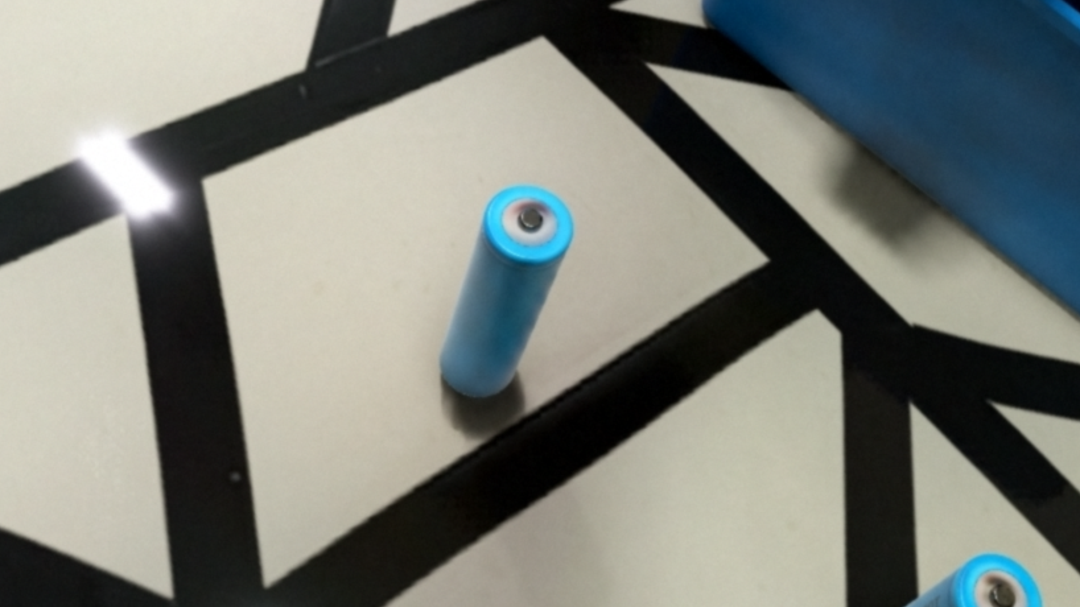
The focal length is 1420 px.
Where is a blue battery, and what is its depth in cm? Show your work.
Pixel: (539, 223)
Edge pixels: (463, 278), (543, 305)
Size in the image = sqrt((543 - 463)^2 + (305 - 278)^2) = 84 px
Actual size ≈ 1.8 cm
Distance = focal length * actual size / size in the image = 1420 * 1.8 / 84 = 30.4 cm
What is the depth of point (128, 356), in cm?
31.8
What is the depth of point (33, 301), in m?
0.318
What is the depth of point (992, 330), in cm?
39.3
